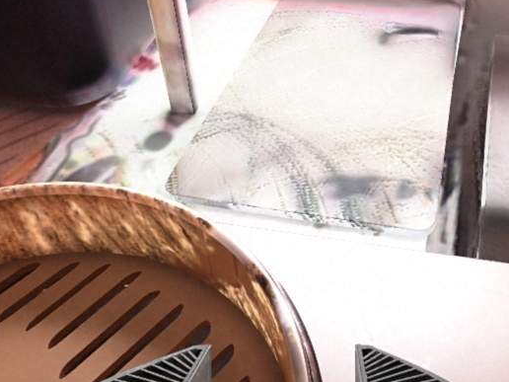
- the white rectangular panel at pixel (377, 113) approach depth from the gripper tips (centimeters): 43.0
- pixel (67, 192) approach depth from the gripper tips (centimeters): 6.3
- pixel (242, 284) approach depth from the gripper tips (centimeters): 4.7
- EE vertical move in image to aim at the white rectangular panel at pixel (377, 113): up
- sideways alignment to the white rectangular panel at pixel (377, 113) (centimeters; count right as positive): 5.7
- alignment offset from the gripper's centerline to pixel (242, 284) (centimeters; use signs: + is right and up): [-2.5, 1.9]
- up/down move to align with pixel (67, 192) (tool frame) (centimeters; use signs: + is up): 5.2
